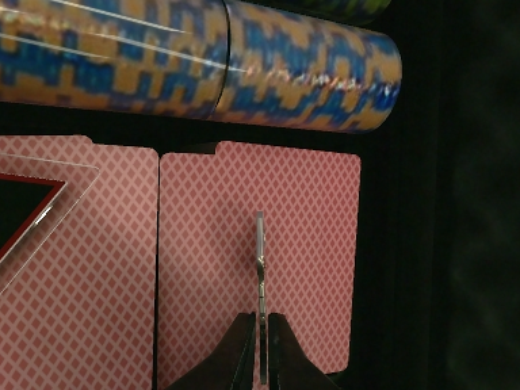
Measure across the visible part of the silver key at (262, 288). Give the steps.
True size ≈ 5.1 cm
Opposite edges: (260, 211), (265, 384)
Apparent size = √((265 − 260)² + (384 − 211)²) = 173 px
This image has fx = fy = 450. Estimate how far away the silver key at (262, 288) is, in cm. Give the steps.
Depth = focal length × true size / apparent size = 450 × 5.1 / 173 = 13.3 cm
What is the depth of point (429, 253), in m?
0.175
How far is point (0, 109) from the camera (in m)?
0.125
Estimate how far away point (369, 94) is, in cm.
15.8
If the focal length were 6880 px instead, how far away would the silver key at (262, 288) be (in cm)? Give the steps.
Depth = focal length × true size / apparent size = 6880 × 5.1 / 173 = 202.8 cm
